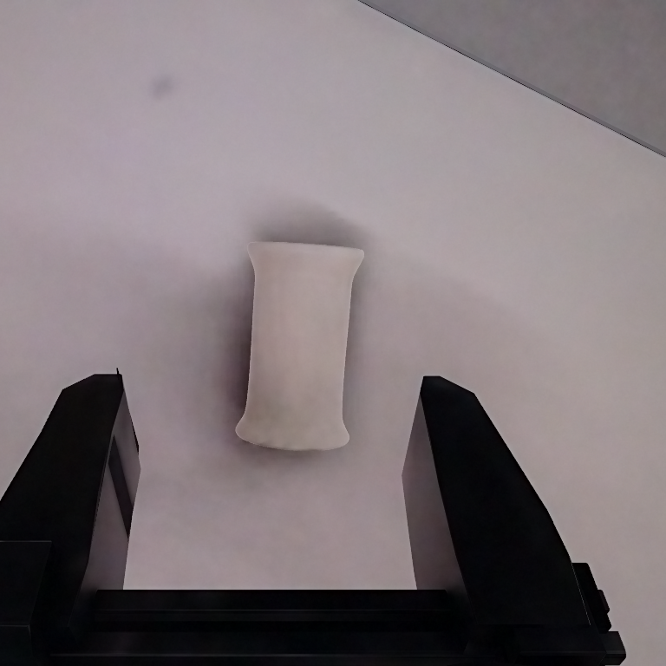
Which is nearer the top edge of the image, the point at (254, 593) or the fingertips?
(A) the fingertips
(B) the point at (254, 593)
(A) the fingertips

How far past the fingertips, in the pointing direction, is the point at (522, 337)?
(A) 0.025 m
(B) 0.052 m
(B) 0.052 m

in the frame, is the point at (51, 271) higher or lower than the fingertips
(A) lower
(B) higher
(B) higher

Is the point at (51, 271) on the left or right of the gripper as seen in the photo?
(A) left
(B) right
(A) left

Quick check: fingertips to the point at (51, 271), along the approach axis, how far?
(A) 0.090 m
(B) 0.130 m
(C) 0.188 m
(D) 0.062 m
(D) 0.062 m

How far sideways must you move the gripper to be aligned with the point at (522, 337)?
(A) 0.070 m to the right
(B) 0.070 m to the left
(A) 0.070 m to the right

